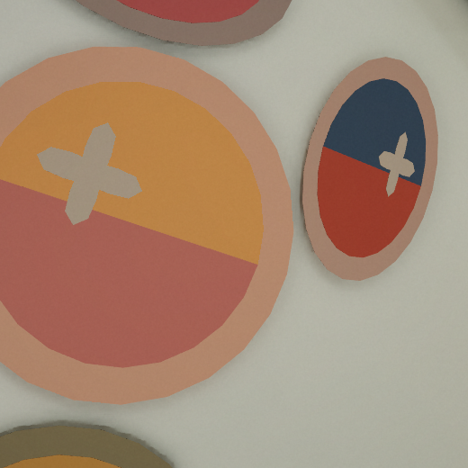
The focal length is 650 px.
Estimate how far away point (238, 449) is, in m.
0.135
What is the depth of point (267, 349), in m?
0.138
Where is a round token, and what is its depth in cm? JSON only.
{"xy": [117, 236], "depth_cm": 12.6}
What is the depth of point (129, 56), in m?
0.129
